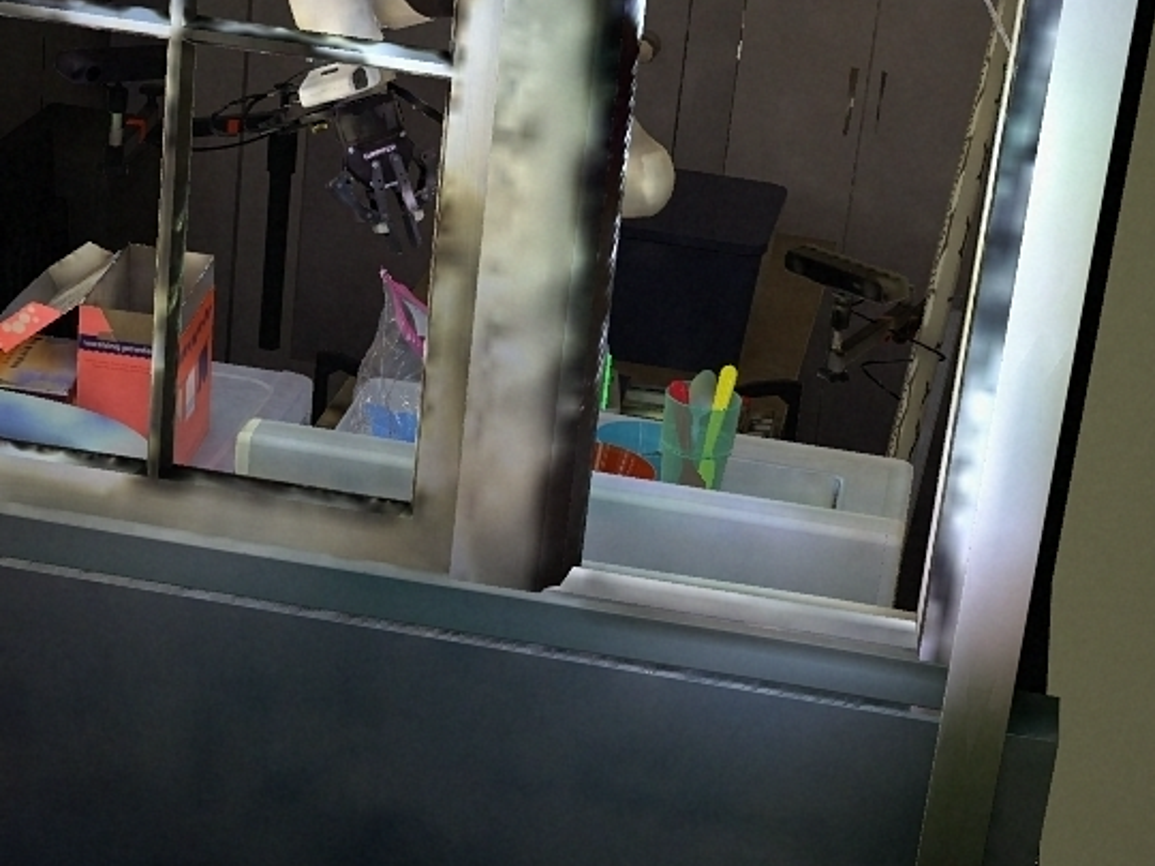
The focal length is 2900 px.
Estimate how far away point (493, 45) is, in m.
2.486
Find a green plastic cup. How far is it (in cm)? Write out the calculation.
Location: (694, 465)
Opposite edges: (661, 434), (733, 442)
Span in pixels = √((733 - 661)² + (442 - 434)²) = 72 px
True span ≈ 8.2 cm
Distance from the camera = focal length × true span / span in pixels = 2900 × 8.2 / 72 = 330.3 cm
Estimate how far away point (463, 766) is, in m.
2.692
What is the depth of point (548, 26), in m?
2.461
